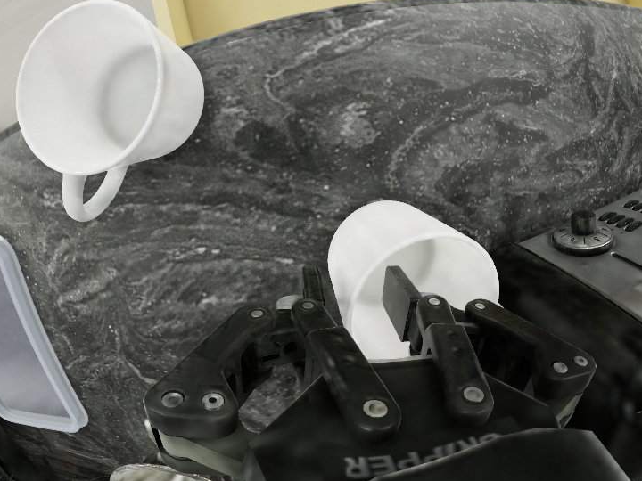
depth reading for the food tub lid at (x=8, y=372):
242 millimetres.
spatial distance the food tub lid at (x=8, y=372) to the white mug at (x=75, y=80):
322 millimetres.
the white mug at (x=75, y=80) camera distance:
144 millimetres.
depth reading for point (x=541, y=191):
240 millimetres.
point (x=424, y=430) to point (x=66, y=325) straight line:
291 millimetres.
